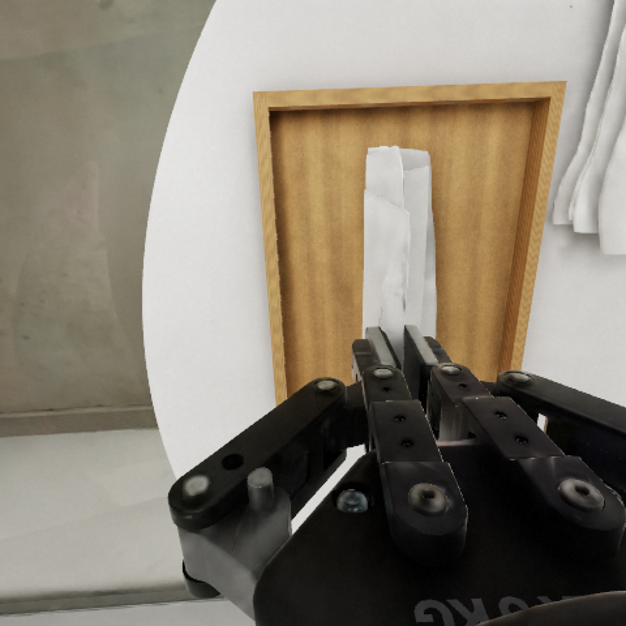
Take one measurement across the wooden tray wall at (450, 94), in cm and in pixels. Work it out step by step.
Physical size ~ 16.4 cm
Endpoints: (267, 101), (551, 91)
Size in the image = sqrt((551 - 267)**2 + (101 - 91)**2) = 284 px
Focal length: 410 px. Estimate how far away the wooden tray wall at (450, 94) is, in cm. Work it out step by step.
Distance from the camera = focal length * physical size / size in the image = 410 * 16.4 / 284 = 23.7 cm
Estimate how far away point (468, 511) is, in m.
0.076
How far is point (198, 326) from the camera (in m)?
0.299
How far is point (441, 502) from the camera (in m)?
0.066
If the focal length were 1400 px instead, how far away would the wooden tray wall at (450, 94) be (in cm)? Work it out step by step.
Distance from the camera = focal length * physical size / size in the image = 1400 * 16.4 / 284 = 80.8 cm
